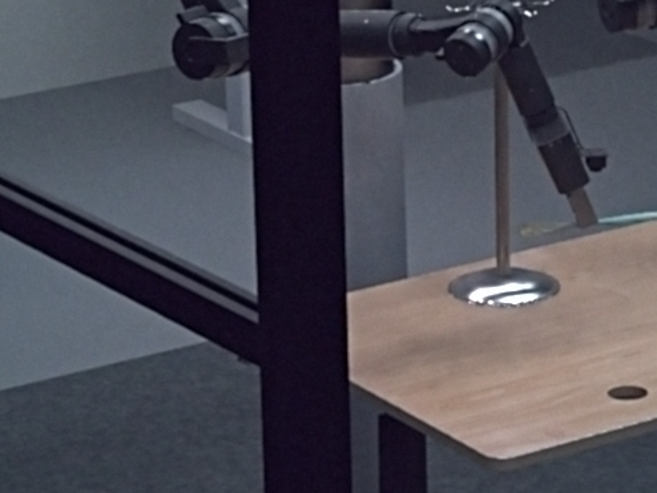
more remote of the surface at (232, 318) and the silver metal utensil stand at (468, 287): The silver metal utensil stand at (468, 287)
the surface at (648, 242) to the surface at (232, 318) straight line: 5.5 feet
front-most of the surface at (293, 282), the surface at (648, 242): The surface at (293, 282)
